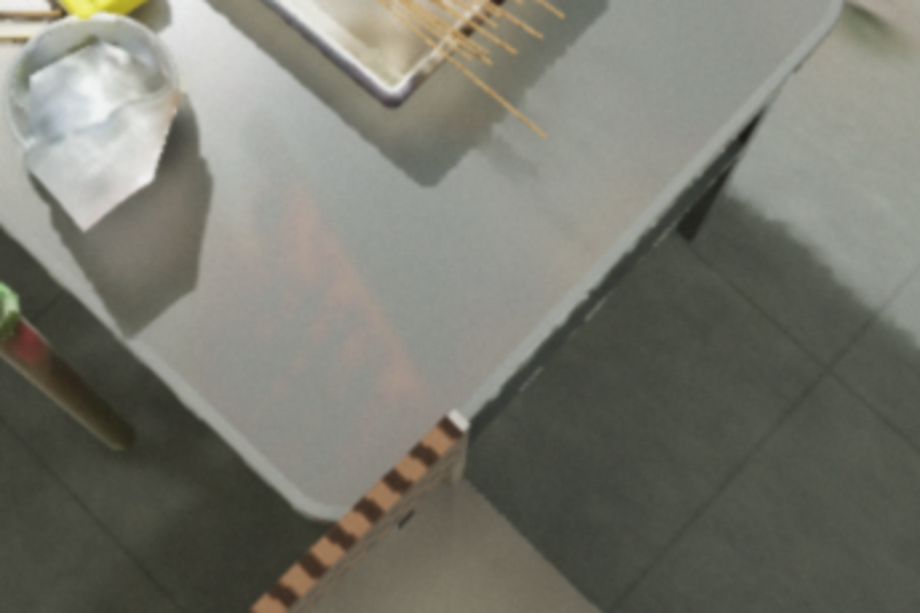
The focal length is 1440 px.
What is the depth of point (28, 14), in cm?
143.4
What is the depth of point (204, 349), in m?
1.336
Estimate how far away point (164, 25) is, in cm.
144.1
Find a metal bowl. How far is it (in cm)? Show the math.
Location: (113, 135)
Endpoints: (29, 155), (169, 51)
Apparent size = √((169 − 29)² + (155 − 51)²) = 174 px
Actual size ≈ 16.6 cm
Depth = focal length × actual size / apparent size = 1440 × 16.6 / 174 = 137.4 cm
